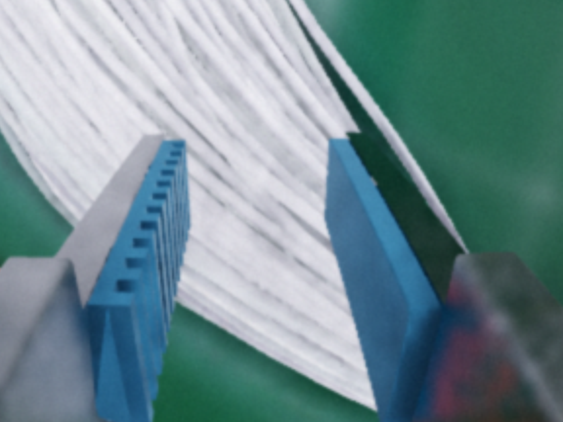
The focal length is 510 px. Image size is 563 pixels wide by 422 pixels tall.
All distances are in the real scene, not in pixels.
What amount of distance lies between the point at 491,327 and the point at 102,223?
41mm

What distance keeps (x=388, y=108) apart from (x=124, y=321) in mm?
144

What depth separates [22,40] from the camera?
137 mm

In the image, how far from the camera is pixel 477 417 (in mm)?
34

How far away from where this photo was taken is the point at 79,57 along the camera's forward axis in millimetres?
134

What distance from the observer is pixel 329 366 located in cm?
14.9

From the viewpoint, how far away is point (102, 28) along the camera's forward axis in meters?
0.137

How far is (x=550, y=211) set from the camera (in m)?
0.180

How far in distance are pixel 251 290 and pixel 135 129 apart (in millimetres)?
57

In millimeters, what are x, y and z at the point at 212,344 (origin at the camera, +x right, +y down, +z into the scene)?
(-24, 48, 177)

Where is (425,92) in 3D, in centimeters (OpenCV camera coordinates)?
(5.0, -4.1, 16.9)

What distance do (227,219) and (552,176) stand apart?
0.412ft

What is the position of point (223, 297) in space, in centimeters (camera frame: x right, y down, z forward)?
(-1.7, 2.6, 14.9)

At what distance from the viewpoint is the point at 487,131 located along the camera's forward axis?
173 millimetres

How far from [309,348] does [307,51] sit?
0.093 m

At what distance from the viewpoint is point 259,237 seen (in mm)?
144

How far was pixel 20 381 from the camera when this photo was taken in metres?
0.027
